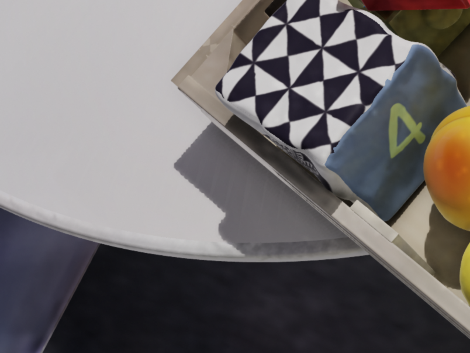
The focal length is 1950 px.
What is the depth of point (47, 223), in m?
1.07
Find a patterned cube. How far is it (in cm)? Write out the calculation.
Position in the image: (330, 71)
Edge pixels: (296, 160), (397, 35)
Span in pixels = sqrt((397 - 296)**2 + (160 - 35)**2) = 161 px
Physical span ~ 7.8 cm
Distance = focal length * physical span / span in pixels = 1950 * 7.8 / 161 = 94.5 cm
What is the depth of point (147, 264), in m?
2.34
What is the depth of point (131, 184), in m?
1.05
